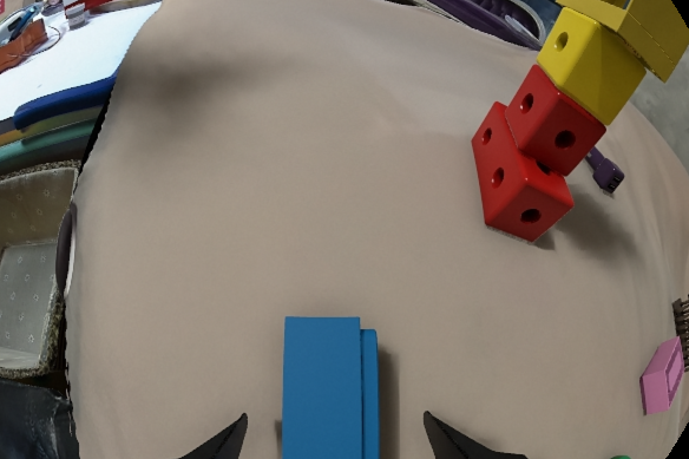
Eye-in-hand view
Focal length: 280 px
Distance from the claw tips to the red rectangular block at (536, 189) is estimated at five inches.
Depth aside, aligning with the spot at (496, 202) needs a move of three inches right and three inches up.
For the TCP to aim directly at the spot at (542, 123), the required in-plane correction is three inches right and four inches up.
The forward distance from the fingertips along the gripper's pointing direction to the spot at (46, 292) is five inches.
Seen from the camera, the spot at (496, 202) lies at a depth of five inches.
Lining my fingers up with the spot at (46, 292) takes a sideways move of twelve inches left.
